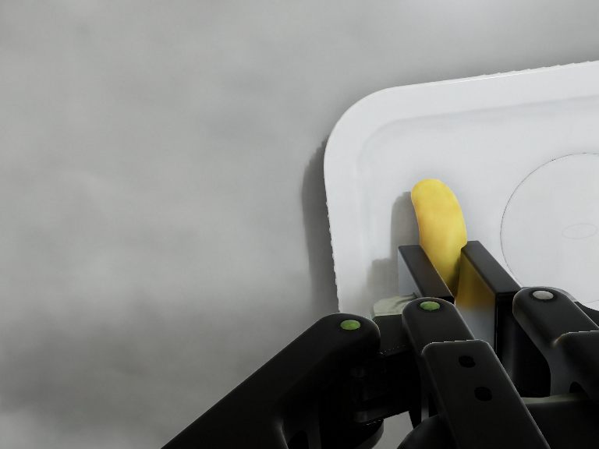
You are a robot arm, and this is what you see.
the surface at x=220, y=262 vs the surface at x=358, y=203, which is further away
That would be the surface at x=220, y=262.
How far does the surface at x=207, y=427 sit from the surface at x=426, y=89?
The distance is about 126 millimeters.
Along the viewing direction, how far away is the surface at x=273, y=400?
Its depth is about 97 millimeters.
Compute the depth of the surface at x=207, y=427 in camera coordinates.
It's 92 millimeters away.
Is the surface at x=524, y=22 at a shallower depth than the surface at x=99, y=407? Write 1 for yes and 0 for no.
1
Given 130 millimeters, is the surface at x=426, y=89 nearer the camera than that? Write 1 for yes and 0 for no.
0
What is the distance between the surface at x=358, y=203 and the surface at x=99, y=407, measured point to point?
approx 143 millimeters
